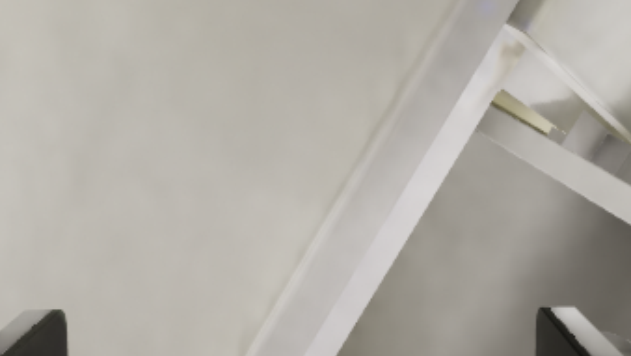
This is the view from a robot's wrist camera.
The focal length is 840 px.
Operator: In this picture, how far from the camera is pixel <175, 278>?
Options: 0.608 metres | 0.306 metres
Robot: 0.306 metres
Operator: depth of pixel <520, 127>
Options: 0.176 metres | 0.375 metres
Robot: 0.375 metres
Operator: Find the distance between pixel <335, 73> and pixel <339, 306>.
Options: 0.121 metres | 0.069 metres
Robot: 0.121 metres
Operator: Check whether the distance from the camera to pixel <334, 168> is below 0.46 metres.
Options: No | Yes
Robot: Yes
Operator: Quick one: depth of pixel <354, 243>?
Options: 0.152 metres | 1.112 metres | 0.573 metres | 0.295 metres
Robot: 0.295 metres
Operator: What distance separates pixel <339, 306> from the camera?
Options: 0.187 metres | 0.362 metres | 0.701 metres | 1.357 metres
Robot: 0.362 metres
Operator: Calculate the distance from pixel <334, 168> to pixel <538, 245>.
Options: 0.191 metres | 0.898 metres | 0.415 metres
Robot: 0.191 metres
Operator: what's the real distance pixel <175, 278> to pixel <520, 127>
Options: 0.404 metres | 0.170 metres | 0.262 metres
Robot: 0.170 metres
